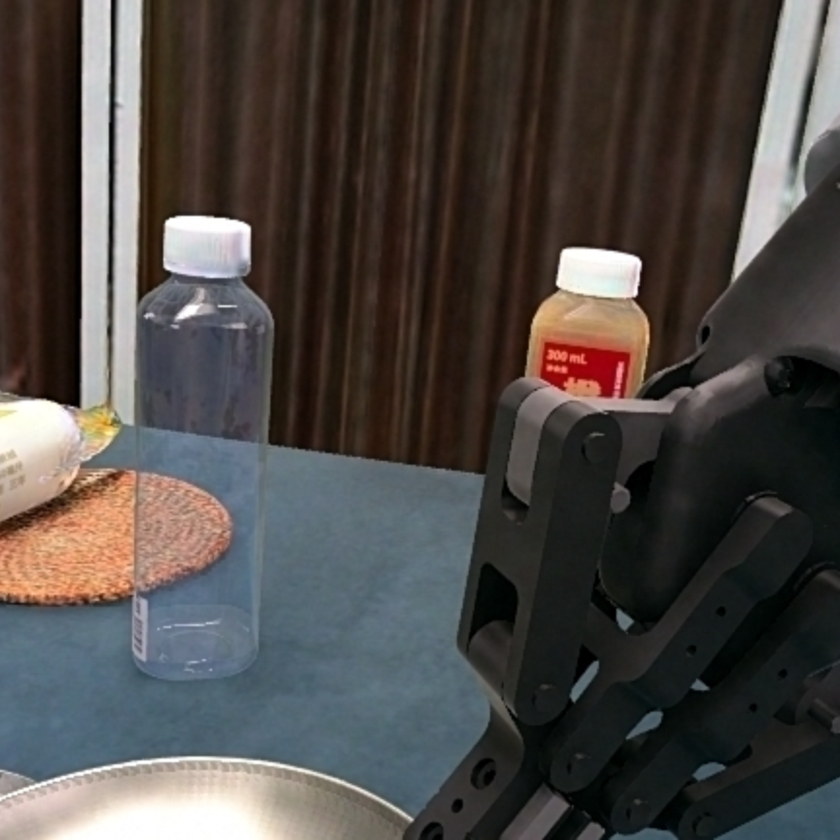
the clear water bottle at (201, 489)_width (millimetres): 48
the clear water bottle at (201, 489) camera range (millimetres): 401
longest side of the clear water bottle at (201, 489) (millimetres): 156
